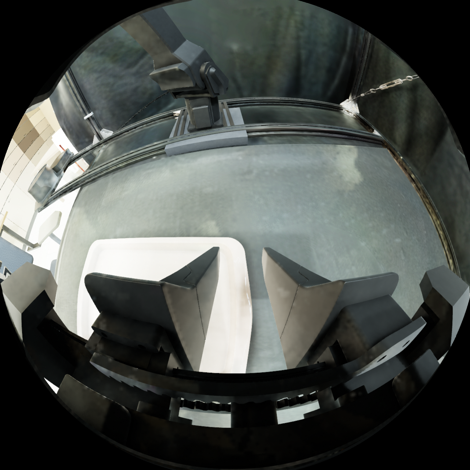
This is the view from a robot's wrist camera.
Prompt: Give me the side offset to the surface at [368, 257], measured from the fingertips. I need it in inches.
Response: Right by 6.2 in

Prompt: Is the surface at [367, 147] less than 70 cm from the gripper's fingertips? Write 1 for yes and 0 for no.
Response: 1

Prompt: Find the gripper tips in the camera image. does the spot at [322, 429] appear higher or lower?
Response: Lower

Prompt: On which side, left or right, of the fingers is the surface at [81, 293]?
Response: Left

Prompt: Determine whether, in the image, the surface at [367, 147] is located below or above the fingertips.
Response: Above

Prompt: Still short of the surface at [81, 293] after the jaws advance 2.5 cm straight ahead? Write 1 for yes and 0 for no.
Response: 0

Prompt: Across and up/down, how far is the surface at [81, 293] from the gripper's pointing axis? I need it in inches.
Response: Left by 8.2 in; down by 2.9 in

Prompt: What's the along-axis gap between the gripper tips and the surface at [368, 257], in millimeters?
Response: 37 mm

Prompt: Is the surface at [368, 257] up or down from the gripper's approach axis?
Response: Down

